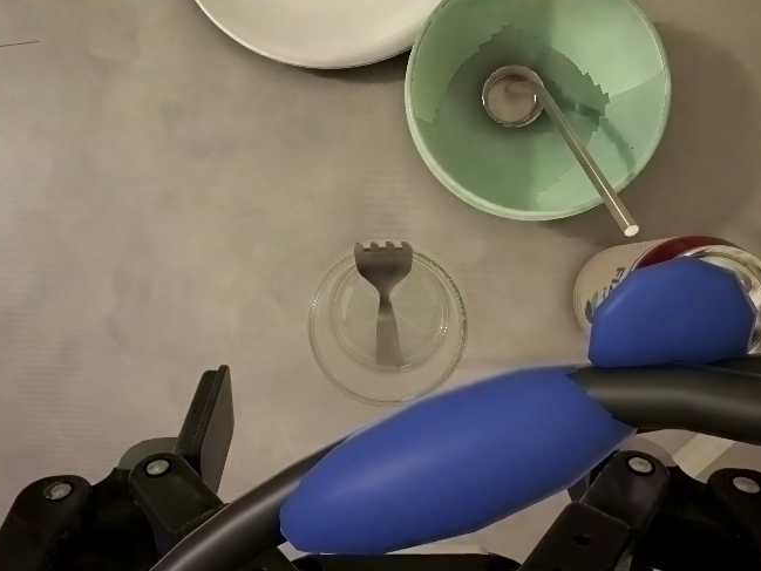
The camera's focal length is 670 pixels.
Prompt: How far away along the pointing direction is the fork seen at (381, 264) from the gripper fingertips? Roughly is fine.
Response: Something like 9 centimeters.

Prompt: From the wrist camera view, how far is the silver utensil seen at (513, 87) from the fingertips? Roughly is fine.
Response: Approximately 25 centimeters.

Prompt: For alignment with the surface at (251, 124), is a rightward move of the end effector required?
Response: No.

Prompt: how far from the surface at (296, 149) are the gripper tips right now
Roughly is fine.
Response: 25 centimeters from the fingertips.

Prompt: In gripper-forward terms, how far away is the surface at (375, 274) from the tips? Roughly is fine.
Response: About 9 centimeters along the axis.

